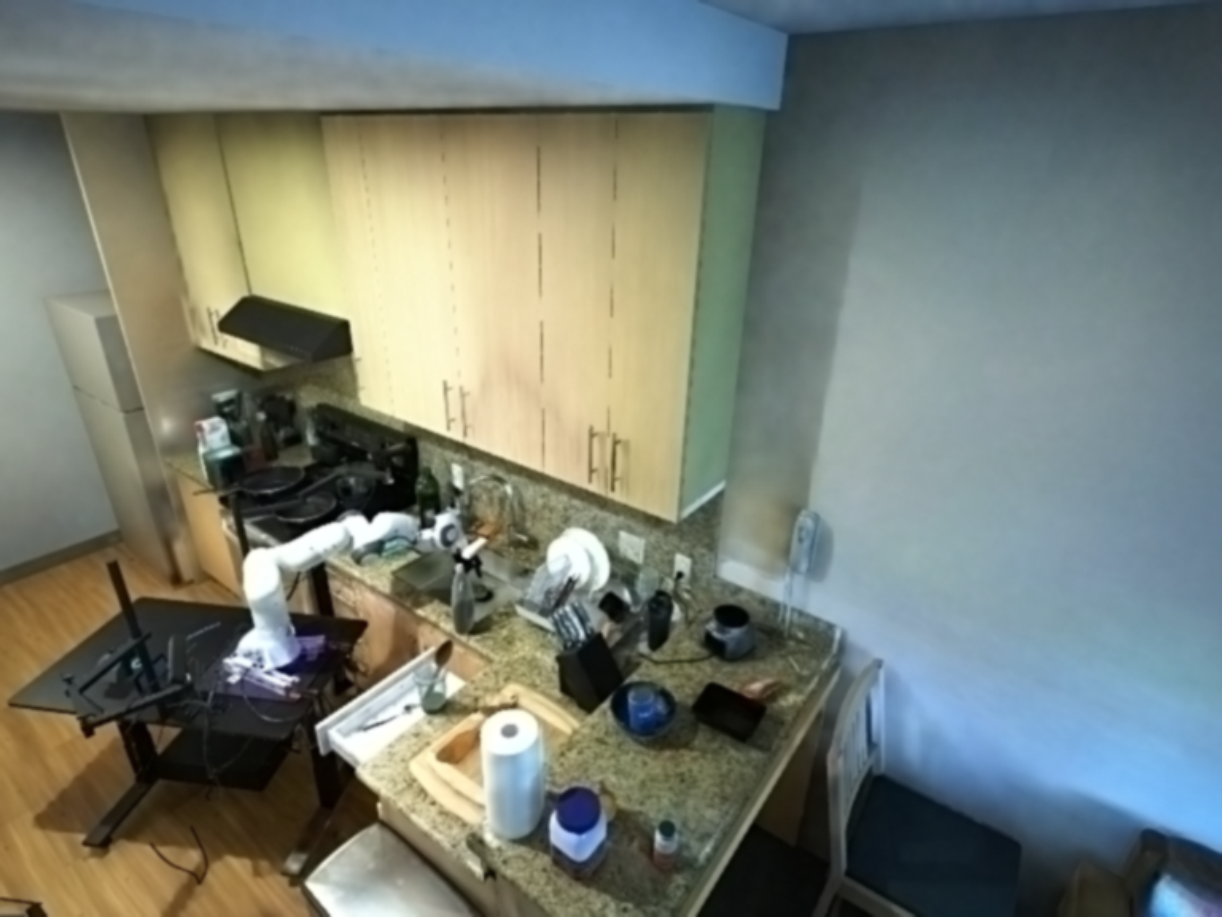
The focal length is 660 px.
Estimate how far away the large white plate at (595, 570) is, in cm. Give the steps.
Real size ≈ 24.8 cm
Opposite edges: (577, 528), (601, 588)
Size in pixels = √((601 − 577)² + (588 − 528)²) = 65 px
Distance from the camera = focal length × real size ÷ size in pixels = 660 × 24.8 ÷ 65 = 251.8 cm
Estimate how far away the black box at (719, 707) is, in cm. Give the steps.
Real size ≈ 18.4 cm
Opposite edges: (697, 697), (757, 725)
Size in pixels = √((757 − 697)² + (725 − 697)²) = 66 px
Distance from the camera = focal length × real size ÷ size in pixels = 660 × 18.4 ÷ 66 = 184.0 cm
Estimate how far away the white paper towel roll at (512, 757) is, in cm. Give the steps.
Real size ≈ 30.9 cm
Opposite edges: (510, 710), (516, 838)
Size in pixels = √((516 − 510)² + (838 − 710)²) = 128 px
Distance from the camera = focal length × real size ÷ size in pixels = 660 × 30.9 ÷ 128 = 159.3 cm
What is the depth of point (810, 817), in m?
2.516
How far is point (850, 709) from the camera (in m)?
1.881
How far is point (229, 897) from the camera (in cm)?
237.1
